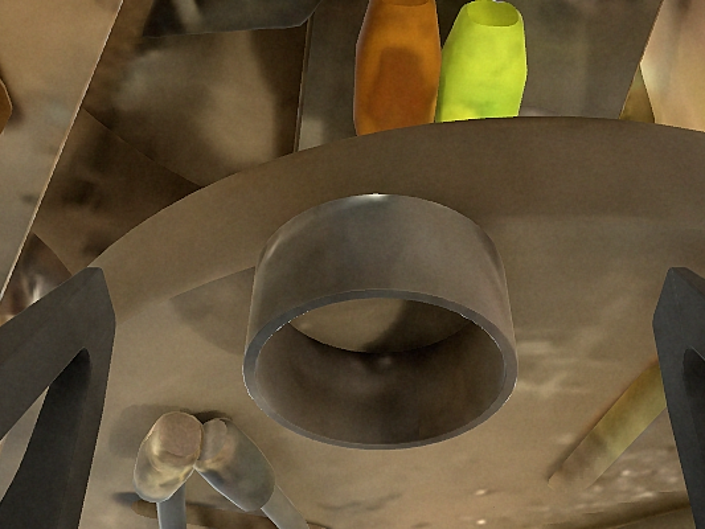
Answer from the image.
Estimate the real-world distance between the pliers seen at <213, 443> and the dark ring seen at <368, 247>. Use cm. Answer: 9.8
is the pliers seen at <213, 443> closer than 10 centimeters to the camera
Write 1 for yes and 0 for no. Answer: 0
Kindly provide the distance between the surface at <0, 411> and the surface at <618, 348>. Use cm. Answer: 16.3
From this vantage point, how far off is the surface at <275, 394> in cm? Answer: 19.4
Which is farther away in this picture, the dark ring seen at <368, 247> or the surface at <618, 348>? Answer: surface at <618, 348>
